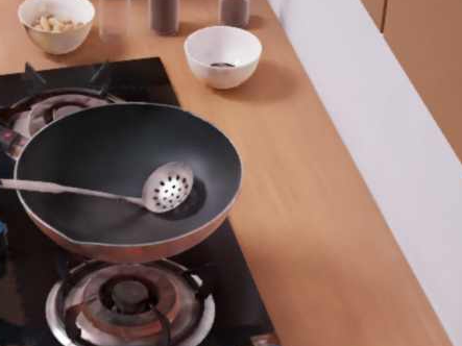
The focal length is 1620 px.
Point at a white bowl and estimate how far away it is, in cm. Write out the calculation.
Location: (208, 46)
Edge pixels: (186, 58), (259, 58)
Size in the image = 259 - 186 = 73 px
True size ≈ 10.9 cm
Depth = focal length · true size / size in the image = 1620 · 10.9 / 73 = 241.9 cm
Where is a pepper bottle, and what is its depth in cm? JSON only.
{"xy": [167, 18], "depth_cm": 255.1}
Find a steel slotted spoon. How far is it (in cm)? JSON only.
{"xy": [166, 169], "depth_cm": 208.7}
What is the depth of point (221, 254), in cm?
215.5
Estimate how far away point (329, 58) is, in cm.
238.6
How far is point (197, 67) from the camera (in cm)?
241.6
